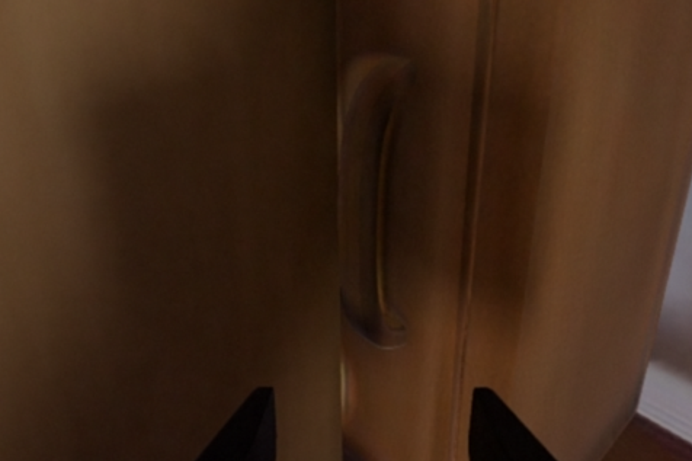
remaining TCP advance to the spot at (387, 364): 7.7 cm
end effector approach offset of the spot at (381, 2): 8.2 cm
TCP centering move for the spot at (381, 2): 0.3 cm right; 5.7 cm up
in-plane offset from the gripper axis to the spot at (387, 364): 0.6 cm right; 5.8 cm down
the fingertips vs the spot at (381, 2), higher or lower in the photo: lower
